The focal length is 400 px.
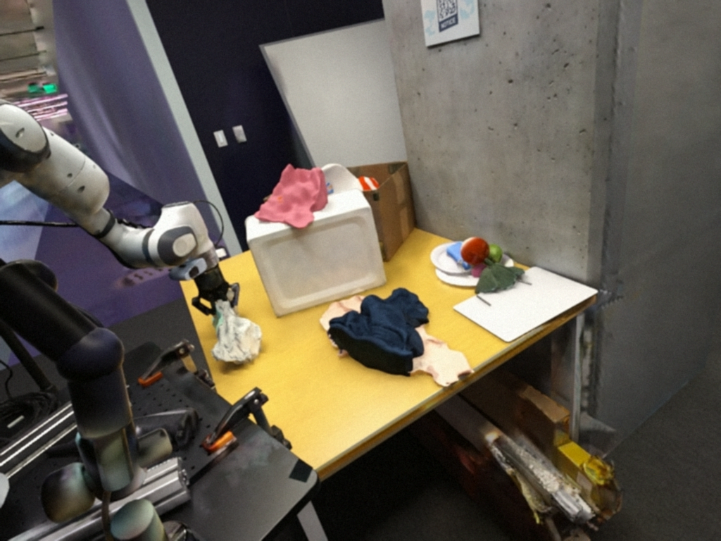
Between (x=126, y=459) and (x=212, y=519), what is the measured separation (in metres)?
0.29

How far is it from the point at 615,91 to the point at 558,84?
0.380 ft

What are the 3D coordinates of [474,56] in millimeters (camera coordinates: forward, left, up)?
(1048, -301, 566)

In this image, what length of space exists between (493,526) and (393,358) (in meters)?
0.82

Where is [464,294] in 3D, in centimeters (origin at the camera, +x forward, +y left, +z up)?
(111.2, -29.2, -6.6)

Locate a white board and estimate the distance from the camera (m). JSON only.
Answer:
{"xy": [517, 318], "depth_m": 0.959}

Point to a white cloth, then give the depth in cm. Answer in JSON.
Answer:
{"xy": [246, 337], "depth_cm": 103.5}

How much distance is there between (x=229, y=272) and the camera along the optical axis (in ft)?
5.36

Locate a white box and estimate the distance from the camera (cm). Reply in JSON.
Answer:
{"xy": [301, 283], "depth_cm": 119.2}

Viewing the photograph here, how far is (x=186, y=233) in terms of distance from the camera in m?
0.94

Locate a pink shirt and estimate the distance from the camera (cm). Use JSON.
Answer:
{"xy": [296, 197], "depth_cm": 114.1}

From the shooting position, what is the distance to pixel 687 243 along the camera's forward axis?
3.913 feet

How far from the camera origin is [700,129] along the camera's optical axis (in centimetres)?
102.9

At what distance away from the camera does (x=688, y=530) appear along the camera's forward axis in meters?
1.13

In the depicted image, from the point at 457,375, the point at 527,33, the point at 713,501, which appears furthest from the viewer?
the point at 713,501

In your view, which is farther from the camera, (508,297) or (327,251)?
(327,251)

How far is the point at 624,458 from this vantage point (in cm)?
135.0

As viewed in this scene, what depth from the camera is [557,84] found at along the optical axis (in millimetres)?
884

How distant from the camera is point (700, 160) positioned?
1.08 m

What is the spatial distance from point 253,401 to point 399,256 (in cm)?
91.7

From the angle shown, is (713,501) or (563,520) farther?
(713,501)
